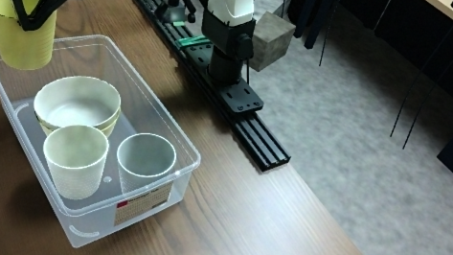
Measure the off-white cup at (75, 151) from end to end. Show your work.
Physical size ≈ 10.1 cm
Endpoints: (75, 124), (75, 199)
Size in the image = 199 − 124 = 75 px
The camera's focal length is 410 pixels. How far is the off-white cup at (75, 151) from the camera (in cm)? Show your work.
Distance from the camera = focal length × physical size ÷ size in the image = 410 × 10.1 ÷ 75 = 55.2 cm
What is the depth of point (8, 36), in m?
0.47
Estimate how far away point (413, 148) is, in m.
2.10
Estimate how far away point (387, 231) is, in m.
1.65
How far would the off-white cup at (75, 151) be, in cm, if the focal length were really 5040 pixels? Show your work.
Distance from the camera = focal length × physical size ÷ size in the image = 5040 × 10.1 ÷ 75 = 678.7 cm
